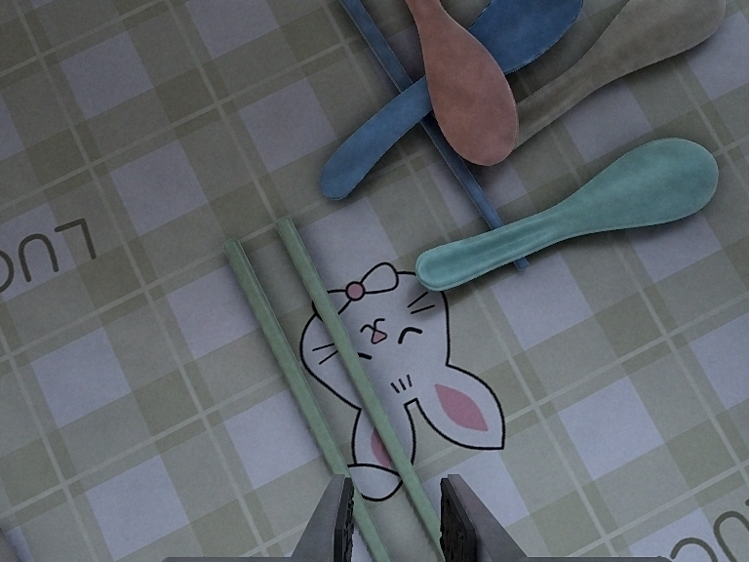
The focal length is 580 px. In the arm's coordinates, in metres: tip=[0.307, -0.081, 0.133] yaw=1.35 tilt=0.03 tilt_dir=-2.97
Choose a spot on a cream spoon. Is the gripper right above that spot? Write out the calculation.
Cream spoon: pixel (611, 53)
Where the gripper would land: (392, 470)
Gap right in the picture ≈ 0.097 m
Gap up in the picture ≈ 0.183 m
Picture right, in the arm's axes = (cos(yaw), sin(yaw)) = (cos(1.35), sin(1.35)) = (0.219, 0.976)
Picture up, in the arm's axes = (-sin(yaw), cos(yaw)) = (-0.976, 0.219)
Move = gap right × picture right + gap up × picture up = 0.097 × (0.219, 0.976) + 0.183 × (-0.976, 0.219) = (-0.157, 0.135) m
Goal = tip + move = (0.307, -0.081) + (-0.157, 0.135) = (0.150, 0.054) m
Distance to move = √((-0.157)² + 0.135²) = 0.207 m
Lined up (within 0.02 m)? 0.207 ≥ 0.02, so no
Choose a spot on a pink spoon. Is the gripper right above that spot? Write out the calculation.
Pink spoon: pixel (481, 95)
Where the gripper would land: (392, 470)
Gap right in the picture ≈ 0.035 m
Gap up in the picture ≈ 0.155 m
Picture right, in the arm's axes = (cos(yaw), sin(yaw)) = (cos(1.35), sin(1.35)) = (0.219, 0.976)
Picture up, in the arm's axes = (-sin(yaw), cos(yaw)) = (-0.976, 0.219)
Move = gap right × picture right + gap up × picture up = 0.035 × (0.219, 0.976) + 0.155 × (-0.976, 0.219) = (-0.144, 0.068) m
Goal = tip + move = (0.307, -0.081) + (-0.144, 0.068) = (0.163, -0.013) m
Distance to move = √((-0.144)² + 0.068²) = 0.159 m
Lined up (within 0.02 m)? 0.159 ≥ 0.02, so no
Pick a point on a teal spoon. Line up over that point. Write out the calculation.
Teal spoon: pixel (677, 168)
Where the gripper would land: (392, 470)
Gap right in the picture ≈ 0.118 m
Gap up in the picture ≈ 0.127 m
Picture right, in the arm's axes = (cos(yaw), sin(yaw)) = (cos(1.35), sin(1.35)) = (0.219, 0.976)
Picture up, in the arm's axes = (-sin(yaw), cos(yaw)) = (-0.976, 0.219)
Move = gap right × picture right + gap up × picture up = 0.118 × (0.219, 0.976) + 0.127 × (-0.976, 0.219) = (-0.098, 0.143) m
Goal = tip + move = (0.307, -0.081) + (-0.098, 0.143) = (0.209, 0.062) m
Distance to move = √((-0.098)² + 0.143²) = 0.173 m
Lined up to begin with (within 0.02 m)? 0.173 ≥ 0.02, so no
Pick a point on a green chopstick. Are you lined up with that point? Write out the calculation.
Green chopstick: pixel (303, 260)
Where the gripper would land: (392, 470)
Gap right in the picture ≈ -0.040 m
Gap up in the picture ≈ 0.090 m
Picture right, in the arm's axes = (cos(yaw), sin(yaw)) = (cos(1.35), sin(1.35)) = (0.219, 0.976)
Picture up, in the arm's axes = (-sin(yaw), cos(yaw)) = (-0.976, 0.219)
Move = gap right × picture right + gap up × picture up = -0.040 × (0.219, 0.976) + 0.090 × (-0.976, 0.219) = (-0.097, -0.019) m
Goal = tip + move = (0.307, -0.081) + (-0.097, -0.019) = (0.210, -0.100) m
Distance to move = √((-0.097)² + (-0.019)²) = 0.099 m
Lined up (within 0.02 m)? 0.099 ≥ 0.02, so no
